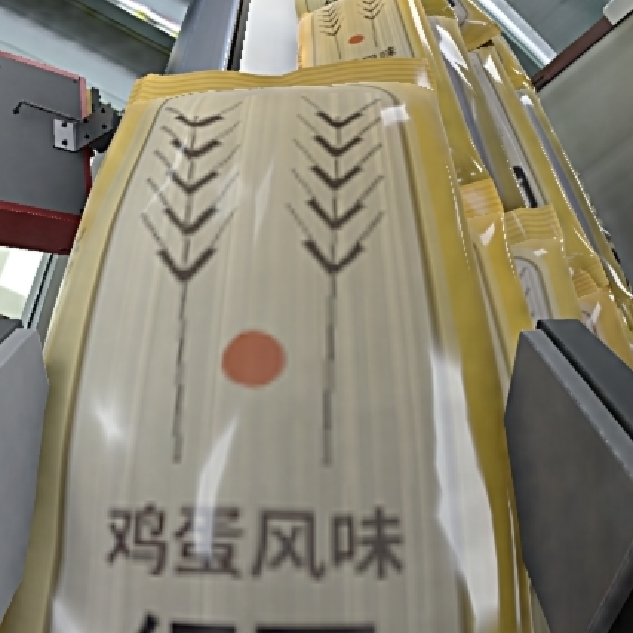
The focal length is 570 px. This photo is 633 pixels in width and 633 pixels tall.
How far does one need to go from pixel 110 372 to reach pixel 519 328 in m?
0.118

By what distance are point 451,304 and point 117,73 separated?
1.827 m

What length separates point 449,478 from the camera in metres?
0.070

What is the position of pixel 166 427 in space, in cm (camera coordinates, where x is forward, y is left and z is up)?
(7.2, 2.0, -1.5)

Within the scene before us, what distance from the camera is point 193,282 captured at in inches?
3.35

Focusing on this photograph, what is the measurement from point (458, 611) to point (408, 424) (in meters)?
0.025

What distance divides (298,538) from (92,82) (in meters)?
1.760

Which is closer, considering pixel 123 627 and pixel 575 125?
pixel 123 627

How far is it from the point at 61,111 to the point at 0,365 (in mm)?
385

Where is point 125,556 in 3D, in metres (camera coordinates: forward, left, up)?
(0.064, 0.024, -0.030)

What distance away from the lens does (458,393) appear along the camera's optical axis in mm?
77

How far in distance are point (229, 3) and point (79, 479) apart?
330 mm

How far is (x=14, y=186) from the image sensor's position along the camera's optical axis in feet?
1.060

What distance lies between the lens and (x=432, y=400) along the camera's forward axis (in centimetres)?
7.5

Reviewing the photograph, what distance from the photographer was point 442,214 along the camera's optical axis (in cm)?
9.6

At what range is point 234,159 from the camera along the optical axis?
0.101 metres

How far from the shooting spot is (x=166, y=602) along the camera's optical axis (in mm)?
61

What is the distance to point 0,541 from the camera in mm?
59

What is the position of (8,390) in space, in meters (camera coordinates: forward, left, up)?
(0.064, 0.039, -0.010)
